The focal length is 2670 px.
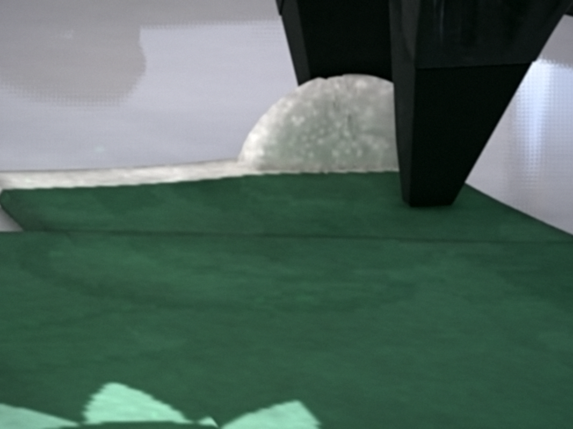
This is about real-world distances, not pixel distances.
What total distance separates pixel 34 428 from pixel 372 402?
0.186 feet

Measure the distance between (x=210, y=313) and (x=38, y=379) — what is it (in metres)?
0.052

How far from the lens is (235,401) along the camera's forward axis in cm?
41.4

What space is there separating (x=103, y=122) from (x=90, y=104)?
0.069ft

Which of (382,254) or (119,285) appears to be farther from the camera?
(382,254)

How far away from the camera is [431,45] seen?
1.744ft

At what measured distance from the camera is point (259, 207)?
1.771 feet

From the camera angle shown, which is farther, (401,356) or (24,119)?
(24,119)

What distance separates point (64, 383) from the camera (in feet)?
1.366

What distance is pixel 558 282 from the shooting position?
50.1 centimetres

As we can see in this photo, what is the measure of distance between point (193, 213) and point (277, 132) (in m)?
0.043

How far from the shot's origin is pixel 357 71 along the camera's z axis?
584mm

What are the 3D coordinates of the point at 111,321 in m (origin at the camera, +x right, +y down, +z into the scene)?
(-0.030, 0.018, 0.451)

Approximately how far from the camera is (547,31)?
542 mm

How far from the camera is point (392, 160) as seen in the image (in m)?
0.577

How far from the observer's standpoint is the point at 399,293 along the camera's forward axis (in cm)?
48.5

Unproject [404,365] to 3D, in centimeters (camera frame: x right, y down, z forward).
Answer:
(1.9, 2.5, 44.0)

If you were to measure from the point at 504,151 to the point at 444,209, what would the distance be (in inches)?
3.59

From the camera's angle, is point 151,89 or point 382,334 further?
point 151,89

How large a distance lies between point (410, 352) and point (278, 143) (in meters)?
0.126

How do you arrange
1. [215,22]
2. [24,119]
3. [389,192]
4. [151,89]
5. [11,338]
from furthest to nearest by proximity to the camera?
[215,22] → [151,89] → [24,119] → [389,192] → [11,338]

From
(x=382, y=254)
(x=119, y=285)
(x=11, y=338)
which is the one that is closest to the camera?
(x=11, y=338)

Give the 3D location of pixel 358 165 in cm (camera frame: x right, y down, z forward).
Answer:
(1.6, -1.1, 57.5)
